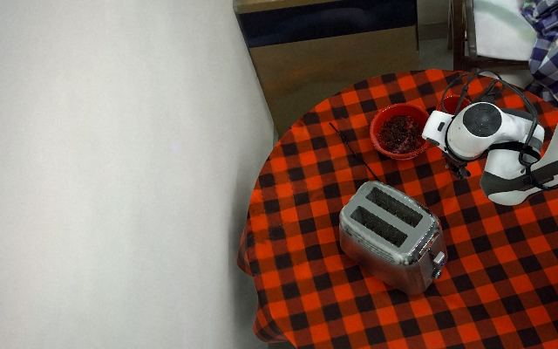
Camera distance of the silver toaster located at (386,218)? 1.7 m
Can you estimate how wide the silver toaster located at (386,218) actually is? 0.3 m
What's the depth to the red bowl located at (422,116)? 2.0 m
